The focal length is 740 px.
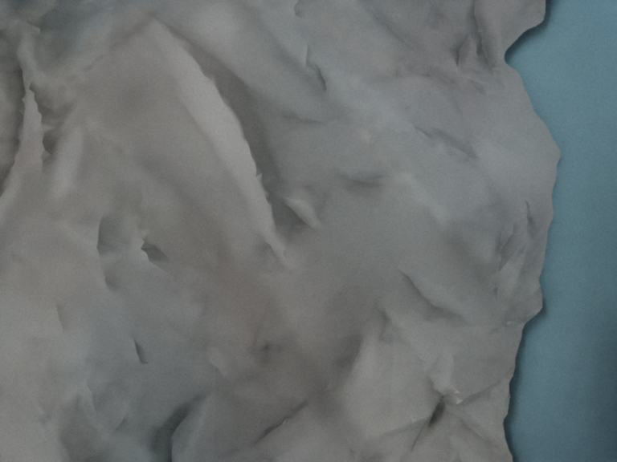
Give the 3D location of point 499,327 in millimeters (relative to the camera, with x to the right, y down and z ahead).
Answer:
(37, 19, 142)

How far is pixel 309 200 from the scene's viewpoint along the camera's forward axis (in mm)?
129

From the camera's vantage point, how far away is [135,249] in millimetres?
118

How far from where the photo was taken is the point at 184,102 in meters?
0.13

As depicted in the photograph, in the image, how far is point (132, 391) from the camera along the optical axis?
118 mm

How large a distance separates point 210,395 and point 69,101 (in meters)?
0.06

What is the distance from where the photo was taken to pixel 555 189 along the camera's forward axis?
14.6cm

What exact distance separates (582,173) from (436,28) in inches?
1.63

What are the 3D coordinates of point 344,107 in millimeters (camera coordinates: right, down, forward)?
(7, -23, 137)

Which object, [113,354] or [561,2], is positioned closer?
[113,354]

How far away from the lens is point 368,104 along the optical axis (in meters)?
0.14

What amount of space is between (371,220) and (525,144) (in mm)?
35

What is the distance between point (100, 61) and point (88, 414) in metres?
0.06

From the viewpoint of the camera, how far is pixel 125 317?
0.385 ft

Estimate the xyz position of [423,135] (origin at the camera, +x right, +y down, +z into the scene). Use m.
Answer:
(0.022, -0.018, 0.140)

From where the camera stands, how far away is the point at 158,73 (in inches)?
5.08

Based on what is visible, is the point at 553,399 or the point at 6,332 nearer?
the point at 6,332

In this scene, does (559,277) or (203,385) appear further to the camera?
(559,277)

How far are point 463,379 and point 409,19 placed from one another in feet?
0.22

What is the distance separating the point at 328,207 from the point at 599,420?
73 mm

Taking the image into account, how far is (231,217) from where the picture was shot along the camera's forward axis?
123 mm
